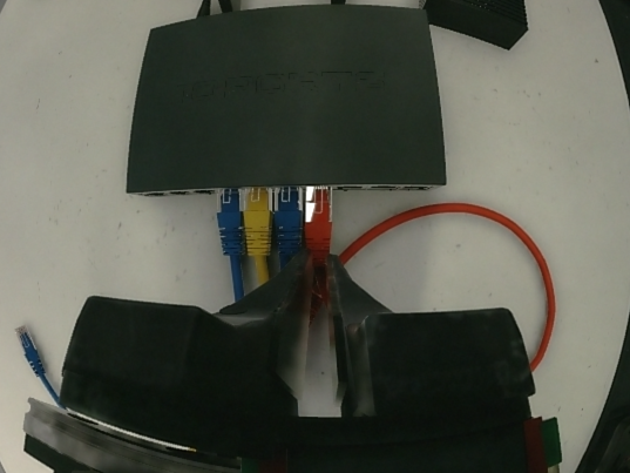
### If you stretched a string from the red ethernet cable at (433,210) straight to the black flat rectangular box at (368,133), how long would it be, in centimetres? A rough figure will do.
5 centimetres

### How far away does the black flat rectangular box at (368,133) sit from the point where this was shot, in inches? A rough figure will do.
5 inches

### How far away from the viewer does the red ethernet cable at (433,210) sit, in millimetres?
151 millimetres

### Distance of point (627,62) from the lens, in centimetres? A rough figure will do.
14 centimetres

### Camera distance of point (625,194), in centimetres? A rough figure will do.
15 centimetres

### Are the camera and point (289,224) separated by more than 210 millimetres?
No

